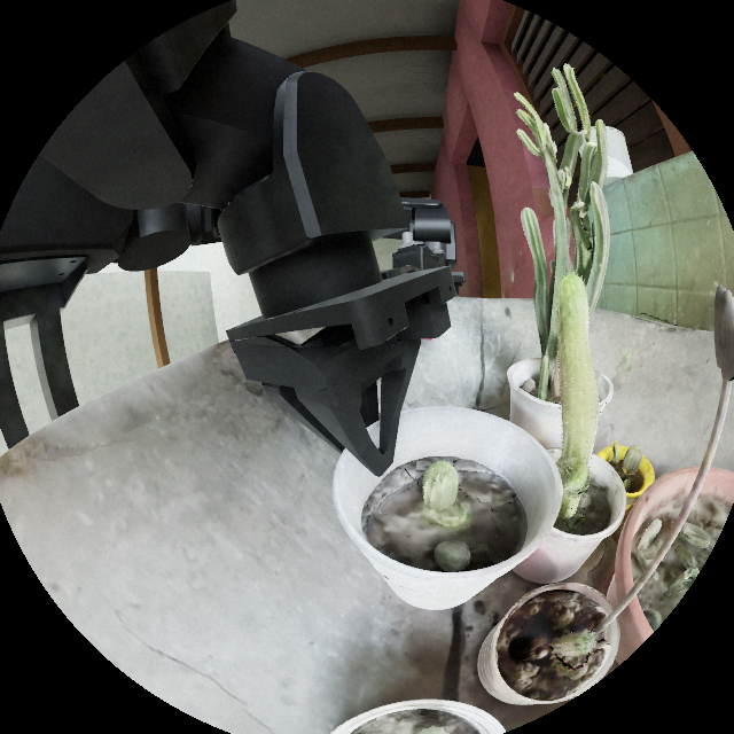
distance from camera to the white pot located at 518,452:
13.2 cm
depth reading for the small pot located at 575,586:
9.4 cm
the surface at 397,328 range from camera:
7.5 cm
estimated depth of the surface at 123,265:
25.4 cm
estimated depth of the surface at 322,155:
6.7 cm
